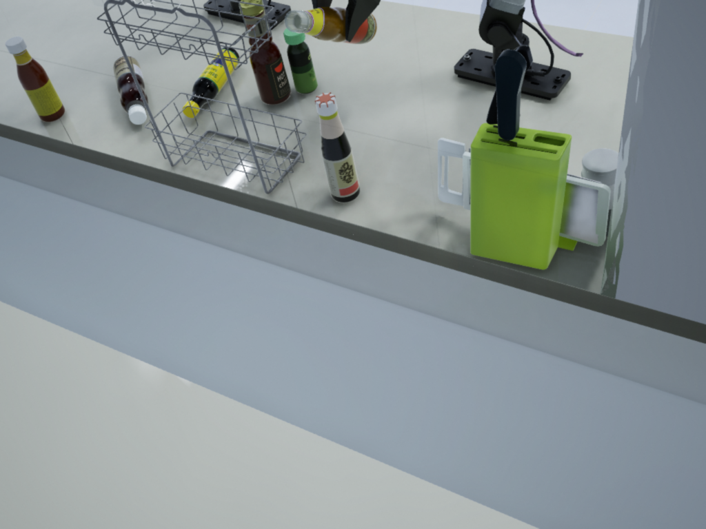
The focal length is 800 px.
Operator: Camera distance of the small green bottle at 303,78?
Robot: 1.47 metres.
Operator: Could you estimate how far the dark navy knife at 509,125 is from the camera?
Robot: 0.97 metres.
Operator: Estimate the extra distance from the camera to the grey wire rack at 255,156 compared with the lime green knife block at 500,200.
Robot: 0.20 metres.
Operator: What depth would a depth sensor at the camera report for the dark sauce bottle at 340,155?
Robot: 1.21 metres.
Operator: Of the spot at pixel 546,235 and the spot at pixel 332,194, which has the smaller depth?
Robot: The spot at pixel 546,235.
Operator: How much more remote from the camera is the spot at pixel 521,33 than the spot at pixel 560,173?
Robot: 0.37 metres.
Operator: Which sits closer to the camera, the spot at pixel 270,69 or the spot at pixel 315,23, in this frame?
Robot: The spot at pixel 315,23.
Operator: Determine the distance from the lime green knife block at 500,200 to the grey wire rack at 255,156.
Robot: 0.41 metres.
